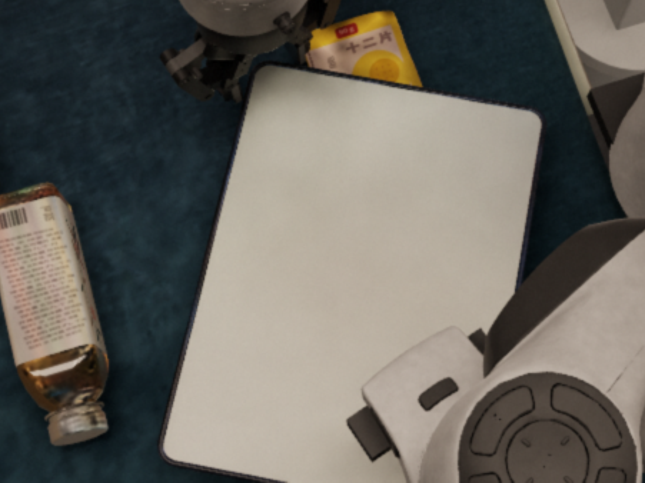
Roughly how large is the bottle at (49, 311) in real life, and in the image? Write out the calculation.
Real size: about 15.9 cm
Opposite edges: (20, 188), (72, 404)
Size in the image = sqrt((72 - 20)^2 + (404 - 188)^2) = 222 px
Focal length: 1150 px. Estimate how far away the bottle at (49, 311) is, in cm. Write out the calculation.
Depth = focal length * real size / size in the image = 1150 * 15.9 / 222 = 82.4 cm
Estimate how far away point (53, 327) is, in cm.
79.6
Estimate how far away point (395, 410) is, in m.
0.598
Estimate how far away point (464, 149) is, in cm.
84.8
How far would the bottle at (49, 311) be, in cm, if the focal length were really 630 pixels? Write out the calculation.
Depth = focal length * real size / size in the image = 630 * 15.9 / 222 = 45.1 cm
